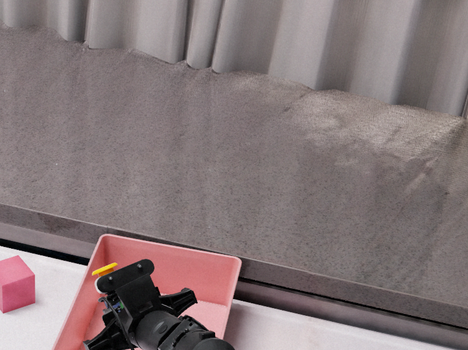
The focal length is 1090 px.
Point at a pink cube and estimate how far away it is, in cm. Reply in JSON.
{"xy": [3, 273], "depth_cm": 176.2}
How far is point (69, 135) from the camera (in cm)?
204.7
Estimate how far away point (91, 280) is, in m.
1.74
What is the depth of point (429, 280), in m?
1.76
